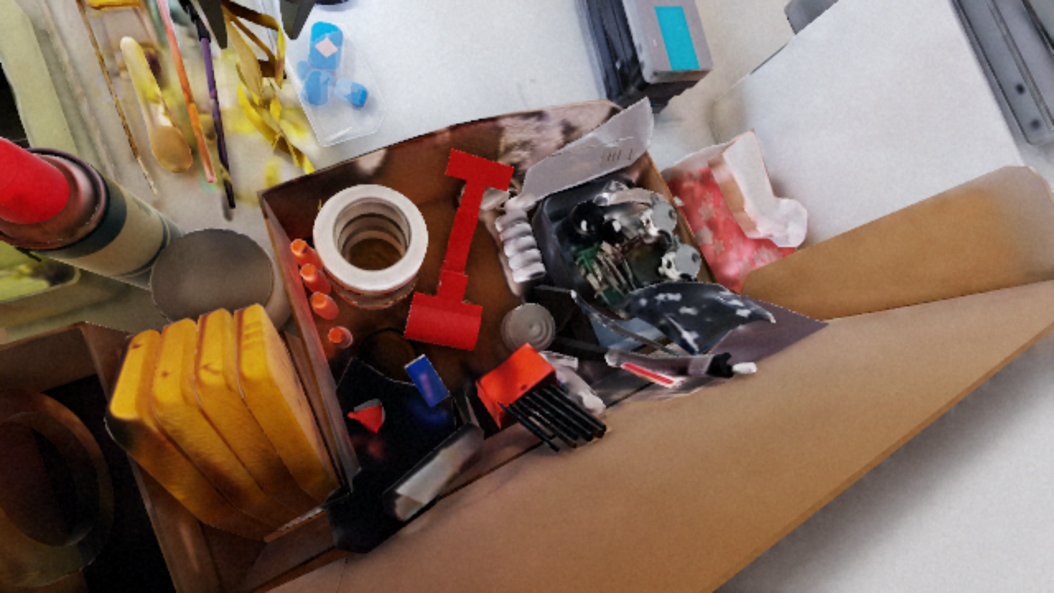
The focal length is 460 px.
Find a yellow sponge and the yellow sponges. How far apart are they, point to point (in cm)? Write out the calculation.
Yellow sponge: pixel (228, 397), depth ≈ 22.2 cm
Yellow sponges: pixel (287, 414), depth ≈ 23.8 cm
Difference across the image ≈ 2.3 cm
Depth difference = 23.8 − 22.2 = 1.6 cm
Total distance = √(difference across the image² + depth difference²) = √(2.3² + 1.6²) = 2.8 cm
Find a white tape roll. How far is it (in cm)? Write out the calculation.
Position in the image: (353, 206)
Edge pixels: (331, 198), (411, 278)
Span in pixels = √((411 − 331)² + (278 − 198)²) = 113 px
Actual span ≈ 7.7 cm
Depth = focal length × actual span / span in pixels = 460 × 7.7 / 113 = 31.3 cm
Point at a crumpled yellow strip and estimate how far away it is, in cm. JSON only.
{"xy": [254, 66], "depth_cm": 33.3}
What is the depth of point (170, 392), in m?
0.21
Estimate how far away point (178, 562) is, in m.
0.24
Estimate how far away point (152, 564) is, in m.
0.32
